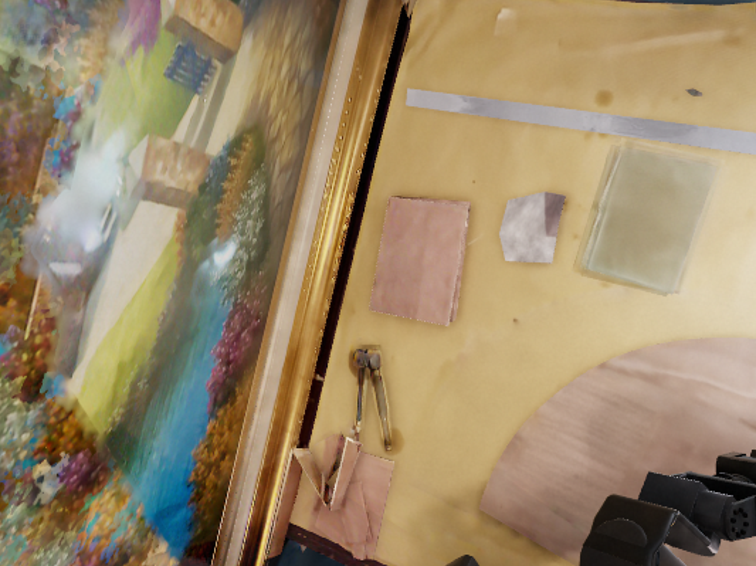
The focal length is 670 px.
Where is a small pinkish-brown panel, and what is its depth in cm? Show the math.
Pixel: (407, 248)
Edge pixels: (408, 317), (428, 201)
Size in pixels = √((428 - 408)² + (317 - 201)²) = 118 px
True size ≈ 17.5 cm
Distance = focal length × true size / size in pixels = 670 × 17.5 / 118 = 99.4 cm
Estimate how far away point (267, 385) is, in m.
0.984
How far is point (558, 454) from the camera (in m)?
0.907
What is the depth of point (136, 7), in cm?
64.9
